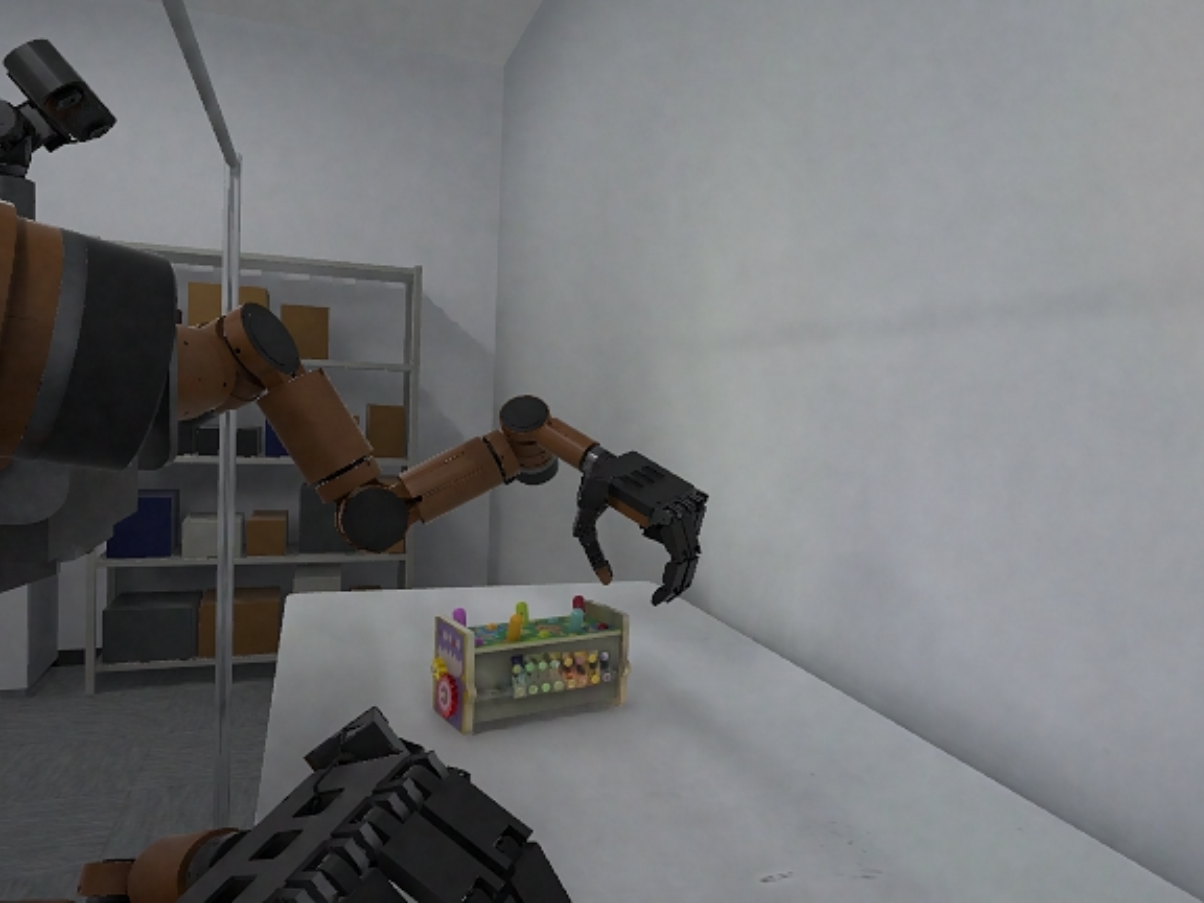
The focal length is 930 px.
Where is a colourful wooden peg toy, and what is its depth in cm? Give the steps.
Position in the image: (500, 655)
Edges: (432, 674), (627, 654)
Size in the image = √((627 − 432)² + (674 − 654)²) = 196 px
Physical size ≈ 26.8 cm
Distance from the camera = focal length × physical size / size in the image = 930 × 26.8 / 196 = 127.2 cm
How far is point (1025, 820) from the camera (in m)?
1.021
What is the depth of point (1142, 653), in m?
0.993
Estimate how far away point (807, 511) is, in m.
1.670
